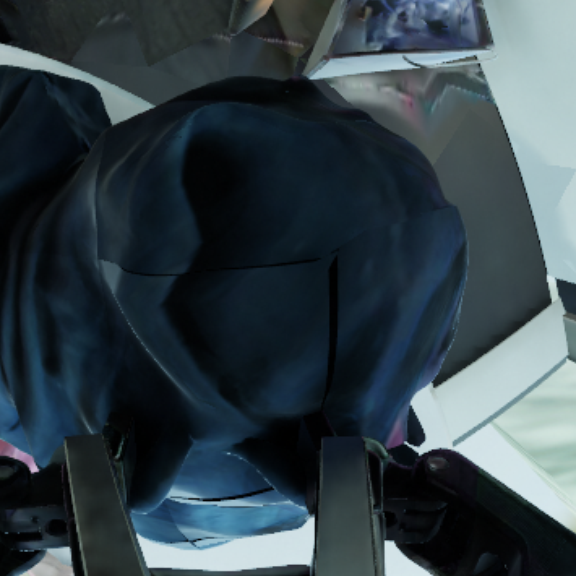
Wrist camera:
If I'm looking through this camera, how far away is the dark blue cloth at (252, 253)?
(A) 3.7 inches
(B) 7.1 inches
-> A
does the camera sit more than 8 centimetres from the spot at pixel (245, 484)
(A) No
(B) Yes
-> B
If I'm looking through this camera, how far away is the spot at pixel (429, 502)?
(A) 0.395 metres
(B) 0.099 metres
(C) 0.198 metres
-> B
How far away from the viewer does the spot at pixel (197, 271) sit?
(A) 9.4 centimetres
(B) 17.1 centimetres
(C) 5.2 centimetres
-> A
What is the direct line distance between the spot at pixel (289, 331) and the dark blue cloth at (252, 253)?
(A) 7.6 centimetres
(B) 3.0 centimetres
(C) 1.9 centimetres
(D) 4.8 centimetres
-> C
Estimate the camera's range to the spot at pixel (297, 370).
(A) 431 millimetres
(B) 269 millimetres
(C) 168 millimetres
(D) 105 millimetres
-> D
